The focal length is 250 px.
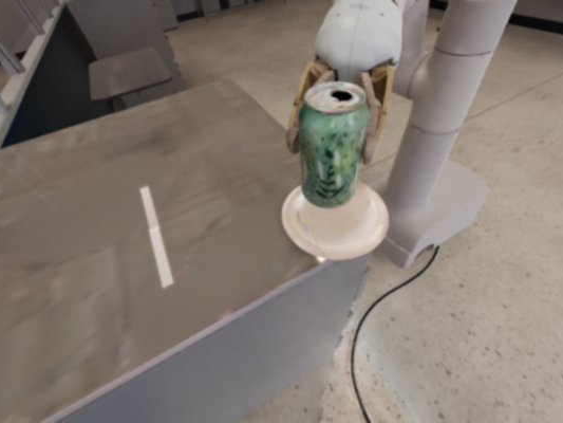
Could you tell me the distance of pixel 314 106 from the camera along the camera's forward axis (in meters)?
0.220

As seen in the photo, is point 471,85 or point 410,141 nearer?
point 471,85

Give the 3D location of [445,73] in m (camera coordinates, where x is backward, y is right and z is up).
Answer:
(-0.652, 0.432, 0.364)

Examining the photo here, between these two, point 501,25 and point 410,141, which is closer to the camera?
point 501,25

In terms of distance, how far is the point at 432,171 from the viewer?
0.874 metres

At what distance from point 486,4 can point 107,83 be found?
158.3cm

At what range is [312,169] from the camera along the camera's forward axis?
25.3cm

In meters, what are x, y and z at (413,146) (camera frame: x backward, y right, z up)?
(-0.833, 0.445, 0.219)

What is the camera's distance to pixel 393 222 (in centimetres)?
106.8

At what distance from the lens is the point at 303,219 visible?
0.331m

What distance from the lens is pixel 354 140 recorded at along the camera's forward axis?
0.726 ft

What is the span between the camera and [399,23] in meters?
0.249

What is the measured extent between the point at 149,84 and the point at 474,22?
1.319m

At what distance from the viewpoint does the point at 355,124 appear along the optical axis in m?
0.211

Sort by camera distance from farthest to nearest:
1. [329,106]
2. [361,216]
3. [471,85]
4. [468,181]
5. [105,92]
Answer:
[105,92] > [468,181] > [471,85] > [361,216] > [329,106]

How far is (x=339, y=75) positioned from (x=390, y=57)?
0.170 feet

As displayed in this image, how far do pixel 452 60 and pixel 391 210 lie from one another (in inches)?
22.88
